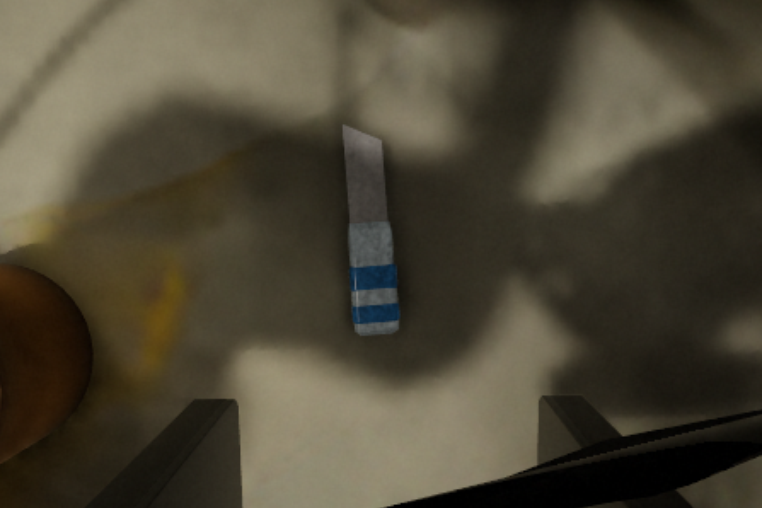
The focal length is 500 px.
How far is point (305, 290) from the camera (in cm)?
24.3
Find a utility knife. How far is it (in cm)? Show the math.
Location: (367, 232)
Opposite edges: (362, 133), (377, 333)
Size in pixels = sqrt((377 - 362)**2 + (333 - 133)**2) = 201 px
Actual size ~ 9.4 cm
Distance from the camera = focal length * actual size / size in pixels = 500 * 9.4 / 201 = 23.4 cm
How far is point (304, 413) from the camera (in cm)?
24.4
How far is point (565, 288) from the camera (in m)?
0.246
